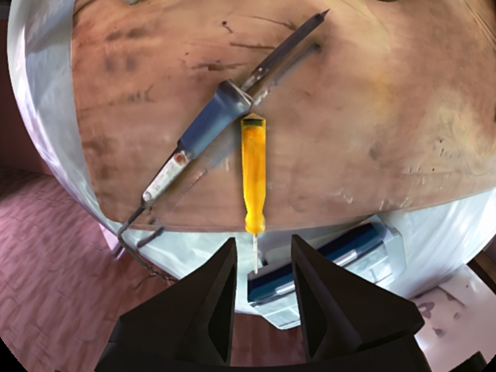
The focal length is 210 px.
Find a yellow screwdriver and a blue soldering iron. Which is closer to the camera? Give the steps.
Yellow screwdriver: at (257, 179), depth ≈ 16.2 cm
Blue soldering iron: at (220, 114), depth ≈ 13.7 cm
Comparison: 13.7 < 16.2
Closer: blue soldering iron
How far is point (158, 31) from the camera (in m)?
0.136
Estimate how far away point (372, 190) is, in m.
0.188
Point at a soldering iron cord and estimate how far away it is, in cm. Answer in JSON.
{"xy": [131, 252], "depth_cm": 22.3}
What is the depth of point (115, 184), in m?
0.183
